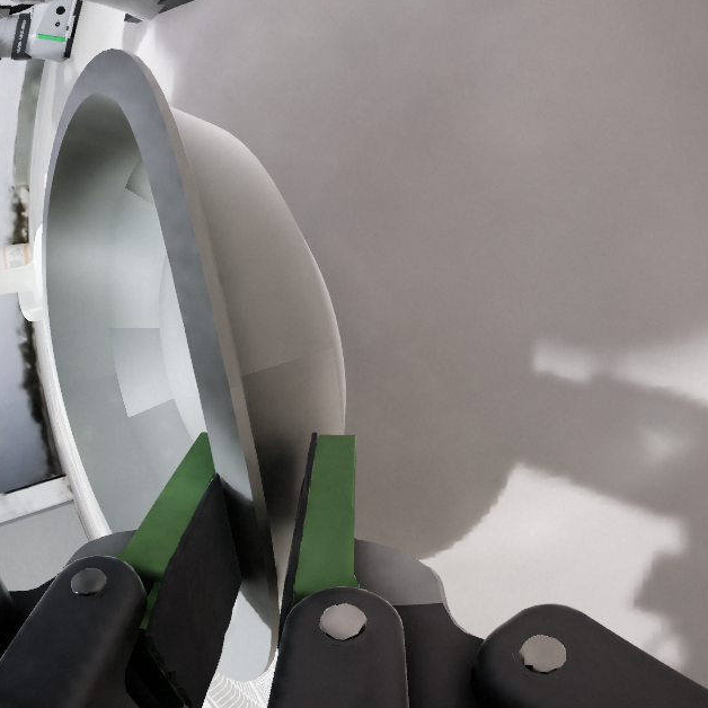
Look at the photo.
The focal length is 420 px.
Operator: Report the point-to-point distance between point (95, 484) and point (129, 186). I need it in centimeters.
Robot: roughly 15.5 cm
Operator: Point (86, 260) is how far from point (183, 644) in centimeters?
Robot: roughly 20.7 cm
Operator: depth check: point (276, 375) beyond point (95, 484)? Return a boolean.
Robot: false
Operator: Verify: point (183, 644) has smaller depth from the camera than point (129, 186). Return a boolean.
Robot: true
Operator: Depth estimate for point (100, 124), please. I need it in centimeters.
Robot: roughly 11.6 cm
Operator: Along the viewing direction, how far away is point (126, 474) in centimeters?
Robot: roughly 20.0 cm
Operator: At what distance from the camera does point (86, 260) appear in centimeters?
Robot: roughly 18.5 cm
